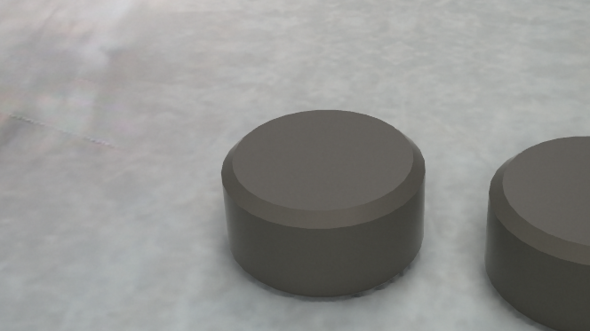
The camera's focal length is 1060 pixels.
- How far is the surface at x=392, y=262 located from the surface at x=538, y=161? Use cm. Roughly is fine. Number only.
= 6
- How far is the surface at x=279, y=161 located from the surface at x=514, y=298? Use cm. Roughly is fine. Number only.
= 9
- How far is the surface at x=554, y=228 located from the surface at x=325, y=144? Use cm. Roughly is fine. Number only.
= 8
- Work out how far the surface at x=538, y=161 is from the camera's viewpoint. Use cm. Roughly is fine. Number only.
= 34
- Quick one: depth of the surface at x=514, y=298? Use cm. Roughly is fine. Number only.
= 33
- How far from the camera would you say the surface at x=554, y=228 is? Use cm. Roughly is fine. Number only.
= 31
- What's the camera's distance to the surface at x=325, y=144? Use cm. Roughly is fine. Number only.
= 36
